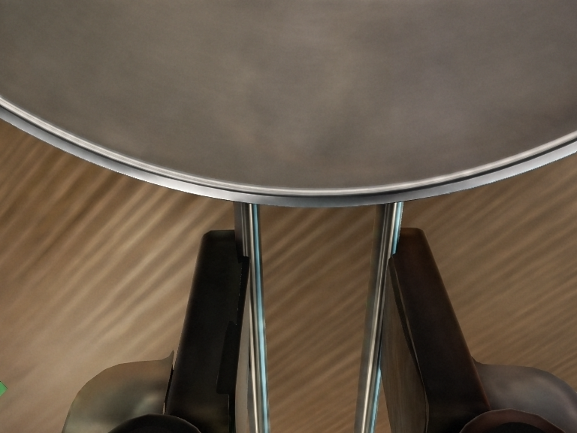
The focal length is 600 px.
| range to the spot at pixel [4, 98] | 2.9 in. |
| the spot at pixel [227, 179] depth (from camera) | 3.1 in. |
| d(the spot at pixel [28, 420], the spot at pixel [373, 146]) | 6.8 in. |
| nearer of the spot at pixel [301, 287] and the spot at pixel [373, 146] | The spot at pixel [373, 146]. |
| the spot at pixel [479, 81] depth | 3.1 in. |
